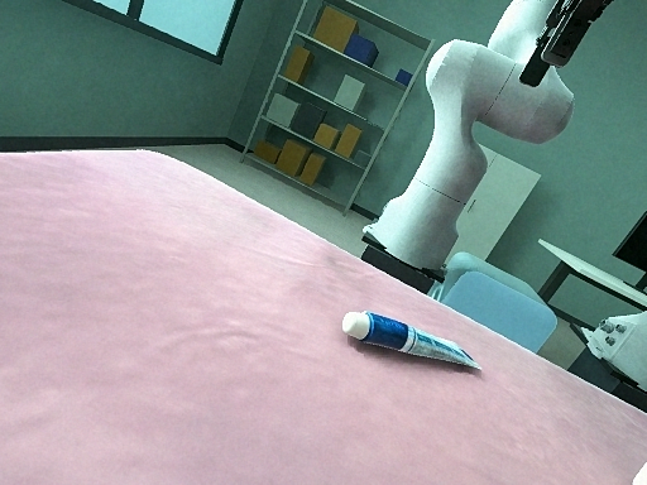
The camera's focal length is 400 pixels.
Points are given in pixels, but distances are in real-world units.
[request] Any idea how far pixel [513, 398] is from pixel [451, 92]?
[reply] approximately 485 millimeters
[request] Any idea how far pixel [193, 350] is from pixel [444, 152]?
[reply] approximately 564 millimeters
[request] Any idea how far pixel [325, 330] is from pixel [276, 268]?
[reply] approximately 111 millimeters
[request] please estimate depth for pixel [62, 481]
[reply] approximately 175 millimeters
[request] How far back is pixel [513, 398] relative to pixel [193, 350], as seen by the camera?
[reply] approximately 161 millimeters
